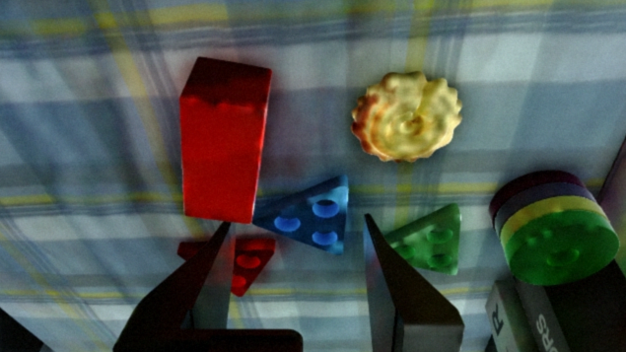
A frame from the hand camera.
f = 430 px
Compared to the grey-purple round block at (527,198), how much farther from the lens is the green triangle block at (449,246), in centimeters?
3.3
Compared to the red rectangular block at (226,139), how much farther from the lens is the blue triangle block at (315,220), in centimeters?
6.0
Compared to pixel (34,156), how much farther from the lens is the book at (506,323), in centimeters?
4.6
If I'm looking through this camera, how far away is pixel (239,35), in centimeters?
15.4
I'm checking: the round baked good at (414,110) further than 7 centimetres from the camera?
Yes.
